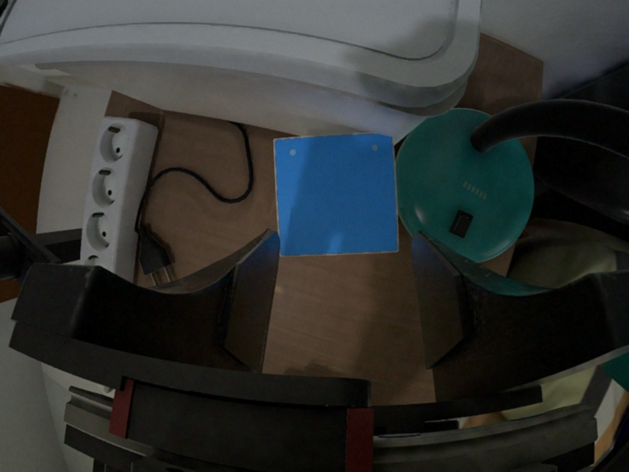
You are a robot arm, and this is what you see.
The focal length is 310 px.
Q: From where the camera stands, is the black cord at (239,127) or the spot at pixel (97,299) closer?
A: The spot at pixel (97,299)
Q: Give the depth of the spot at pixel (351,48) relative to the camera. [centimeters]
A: 7.6cm
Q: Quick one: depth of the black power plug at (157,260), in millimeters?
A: 273mm
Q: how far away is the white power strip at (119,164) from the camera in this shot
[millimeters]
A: 243mm
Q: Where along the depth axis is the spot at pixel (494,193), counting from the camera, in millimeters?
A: 222mm
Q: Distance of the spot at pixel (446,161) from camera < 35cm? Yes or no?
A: Yes
